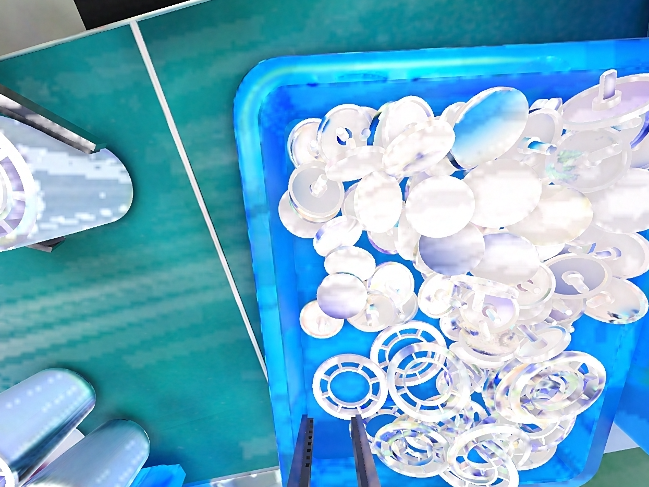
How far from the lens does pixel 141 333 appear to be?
0.558 feet

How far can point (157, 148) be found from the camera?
0.137 meters

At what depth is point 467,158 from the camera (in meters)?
0.106

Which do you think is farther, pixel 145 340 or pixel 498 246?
pixel 145 340

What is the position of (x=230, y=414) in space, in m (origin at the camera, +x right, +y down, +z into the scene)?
(-0.081, 0.150, 0.191)

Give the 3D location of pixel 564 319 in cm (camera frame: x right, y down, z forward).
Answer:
(16.5, 5.2, 14.5)

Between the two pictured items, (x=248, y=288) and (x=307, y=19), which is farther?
(x=248, y=288)

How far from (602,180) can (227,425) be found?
30.8 centimetres

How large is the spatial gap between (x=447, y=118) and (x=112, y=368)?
0.968 feet

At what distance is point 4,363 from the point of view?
6.95 inches

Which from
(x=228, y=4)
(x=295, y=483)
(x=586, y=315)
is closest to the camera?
(x=295, y=483)

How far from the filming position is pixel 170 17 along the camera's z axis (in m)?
0.120

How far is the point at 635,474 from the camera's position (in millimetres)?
216

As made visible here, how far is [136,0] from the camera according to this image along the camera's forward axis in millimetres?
447

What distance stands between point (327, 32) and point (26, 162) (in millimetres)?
152

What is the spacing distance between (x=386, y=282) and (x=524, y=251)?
2.90 inches

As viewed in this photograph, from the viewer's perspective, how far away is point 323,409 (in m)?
0.181
